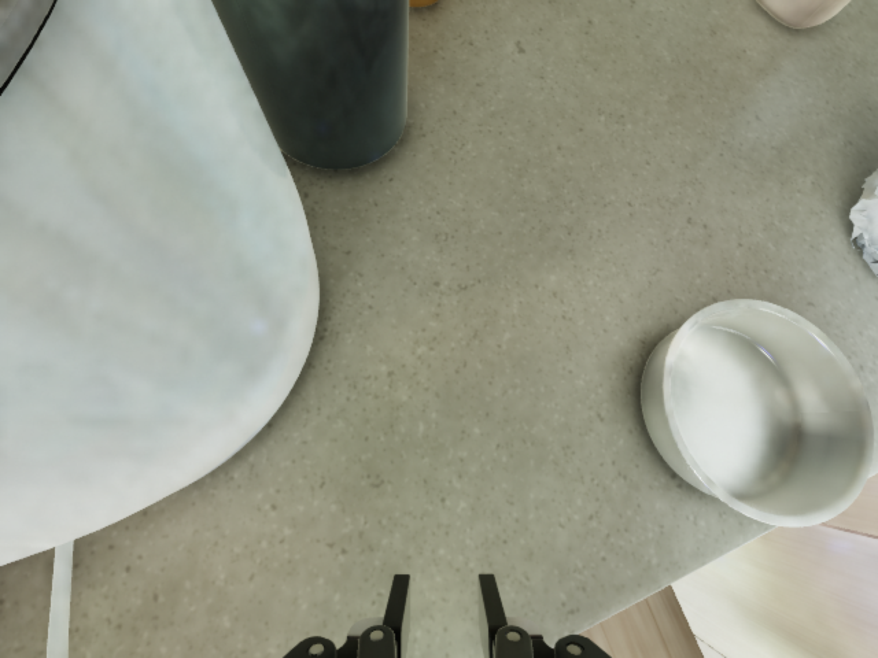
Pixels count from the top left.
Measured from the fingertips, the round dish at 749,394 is 10.1 inches away.
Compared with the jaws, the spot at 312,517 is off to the left.
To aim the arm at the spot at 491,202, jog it 1.6 inches right and 9.2 inches up.
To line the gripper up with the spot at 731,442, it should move 8.0 inches right and 2.1 inches up.
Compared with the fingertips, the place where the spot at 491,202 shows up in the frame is higher.
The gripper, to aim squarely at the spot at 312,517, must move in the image up.
